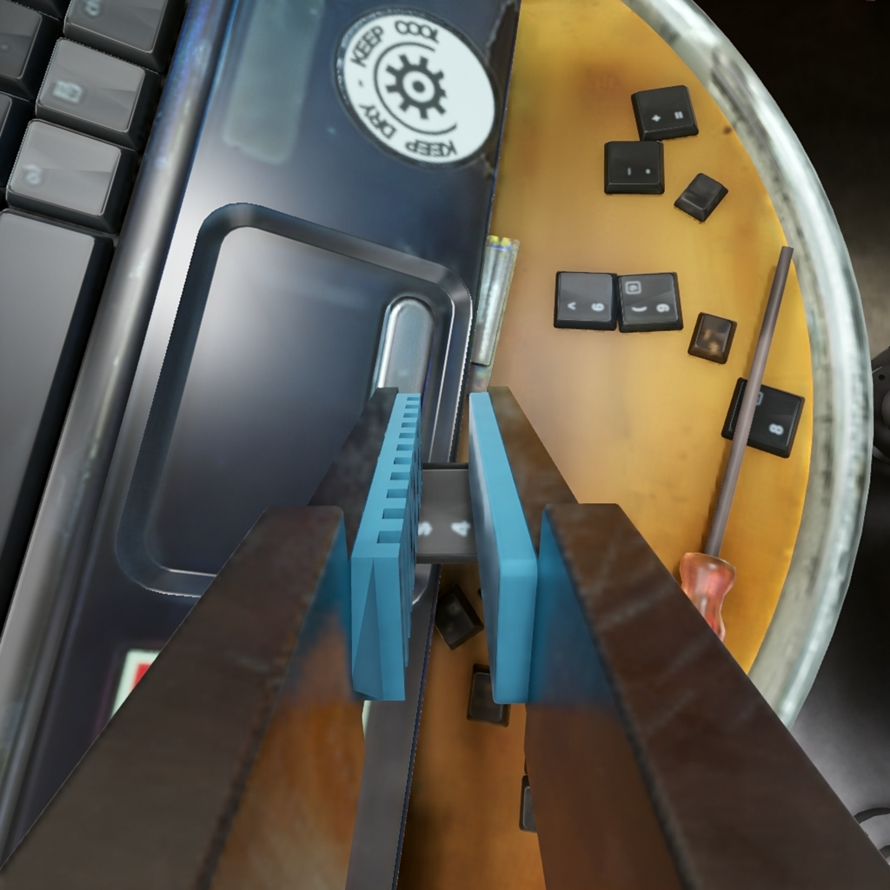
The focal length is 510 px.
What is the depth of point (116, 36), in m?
0.101
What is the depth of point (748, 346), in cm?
14.2
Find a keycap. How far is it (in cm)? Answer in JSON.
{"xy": [653, 300], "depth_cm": 14.4}
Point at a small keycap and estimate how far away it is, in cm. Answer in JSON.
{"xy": [707, 194], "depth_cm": 15.0}
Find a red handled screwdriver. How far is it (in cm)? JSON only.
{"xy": [701, 588], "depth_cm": 12.0}
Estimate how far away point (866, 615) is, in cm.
39.0
